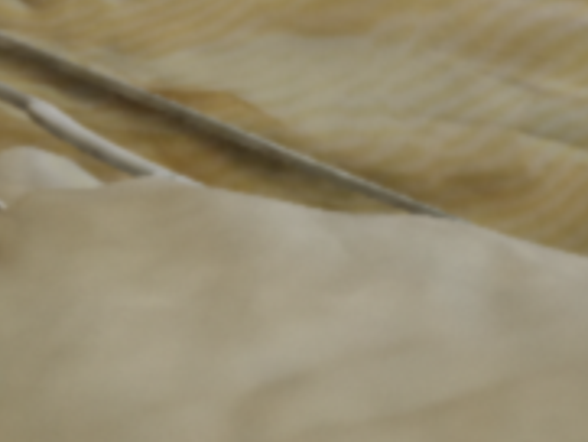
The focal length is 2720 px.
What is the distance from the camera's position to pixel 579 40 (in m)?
1.021

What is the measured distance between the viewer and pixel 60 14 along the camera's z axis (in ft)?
3.396

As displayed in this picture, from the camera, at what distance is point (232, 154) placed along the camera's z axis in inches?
39.27

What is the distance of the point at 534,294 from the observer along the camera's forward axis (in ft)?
2.339

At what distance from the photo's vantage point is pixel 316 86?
102.1 centimetres

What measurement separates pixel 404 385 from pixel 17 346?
10.1 cm

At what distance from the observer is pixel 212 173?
99.7 centimetres

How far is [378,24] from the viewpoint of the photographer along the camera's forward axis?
1026 mm

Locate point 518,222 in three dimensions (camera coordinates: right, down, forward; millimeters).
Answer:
(82, 1, 1003)

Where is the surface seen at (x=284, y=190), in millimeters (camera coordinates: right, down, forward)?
(-4, -11, 996)

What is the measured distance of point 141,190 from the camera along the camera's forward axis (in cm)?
77.4

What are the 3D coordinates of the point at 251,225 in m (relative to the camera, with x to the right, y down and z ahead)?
(-0.011, 0.001, 0.733)

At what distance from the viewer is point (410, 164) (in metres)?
1.012
